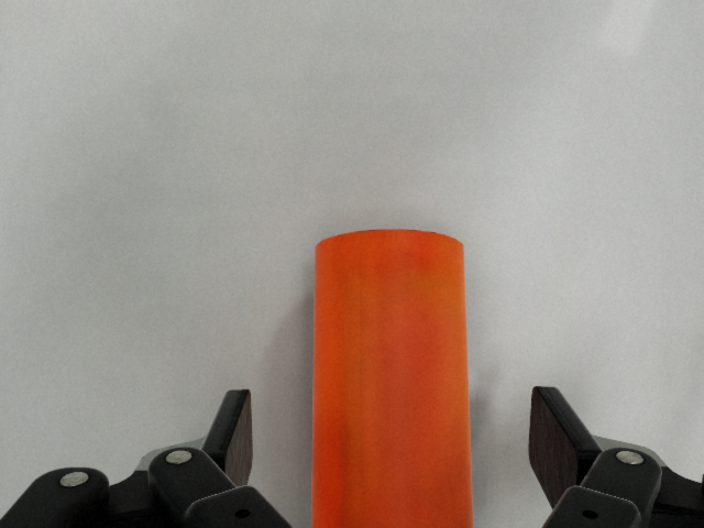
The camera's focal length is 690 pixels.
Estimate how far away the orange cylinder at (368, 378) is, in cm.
19.1
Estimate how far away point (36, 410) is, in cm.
22.4
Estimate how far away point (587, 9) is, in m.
0.256
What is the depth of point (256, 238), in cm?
23.6
